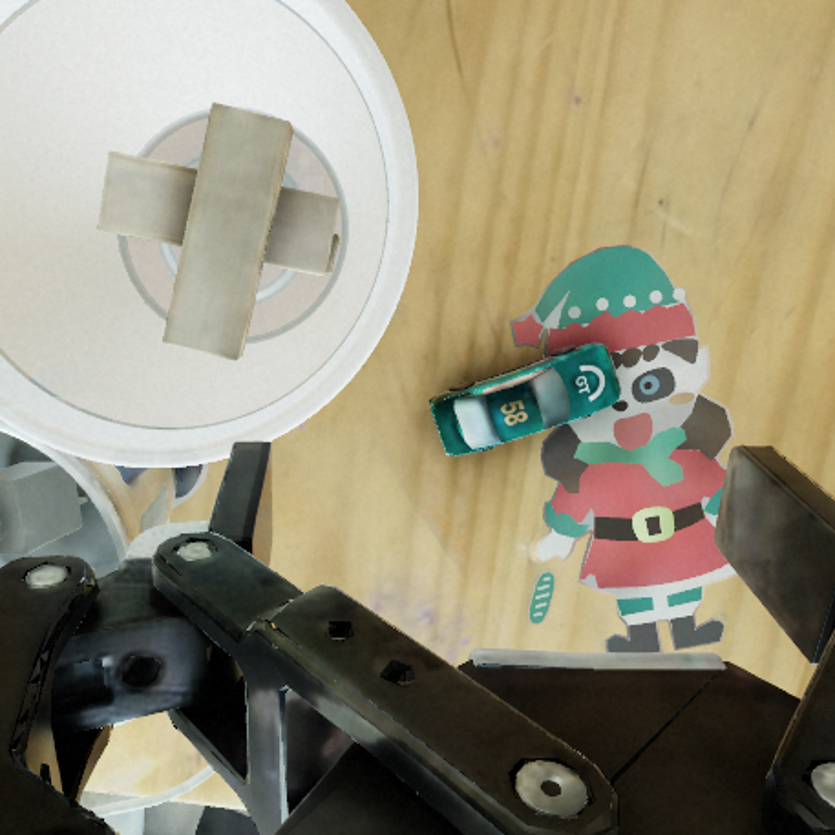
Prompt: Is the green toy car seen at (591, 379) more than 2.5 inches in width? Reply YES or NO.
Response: NO

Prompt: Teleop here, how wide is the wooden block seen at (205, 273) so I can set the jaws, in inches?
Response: 1.0

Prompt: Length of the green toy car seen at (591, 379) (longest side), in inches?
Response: 2.7

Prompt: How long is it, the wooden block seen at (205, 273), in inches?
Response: 3.0

